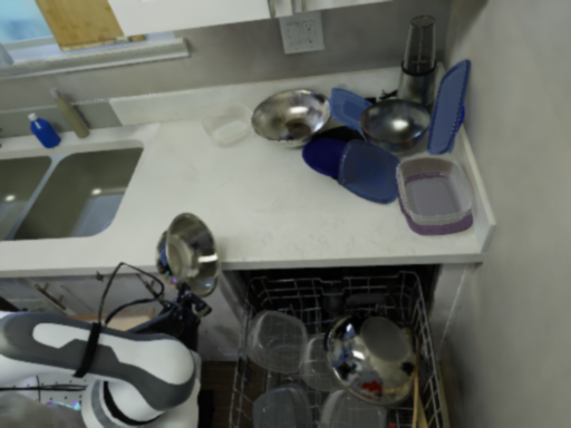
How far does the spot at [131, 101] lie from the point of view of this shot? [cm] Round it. 144 cm
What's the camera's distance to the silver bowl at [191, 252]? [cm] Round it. 101 cm
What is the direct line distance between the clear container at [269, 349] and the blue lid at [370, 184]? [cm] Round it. 53 cm
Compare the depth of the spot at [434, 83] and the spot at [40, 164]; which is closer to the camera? the spot at [434, 83]
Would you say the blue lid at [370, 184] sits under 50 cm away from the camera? no
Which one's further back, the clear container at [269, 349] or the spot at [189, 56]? the spot at [189, 56]
